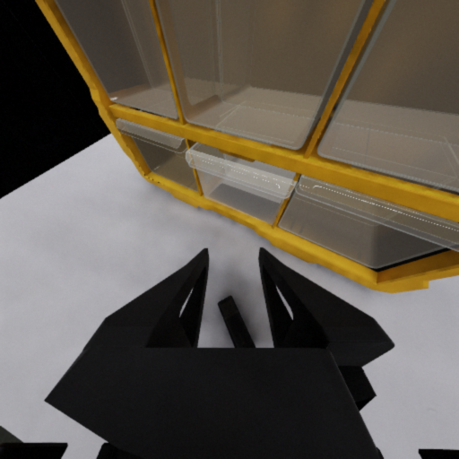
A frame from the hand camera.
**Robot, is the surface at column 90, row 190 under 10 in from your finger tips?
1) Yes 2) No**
2

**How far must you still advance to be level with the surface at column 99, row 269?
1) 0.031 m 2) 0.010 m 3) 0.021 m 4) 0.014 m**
1

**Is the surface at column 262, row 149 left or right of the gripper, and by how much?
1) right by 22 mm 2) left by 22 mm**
1

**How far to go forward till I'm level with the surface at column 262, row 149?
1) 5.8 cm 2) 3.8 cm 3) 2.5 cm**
2

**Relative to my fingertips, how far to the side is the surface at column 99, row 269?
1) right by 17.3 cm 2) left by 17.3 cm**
2

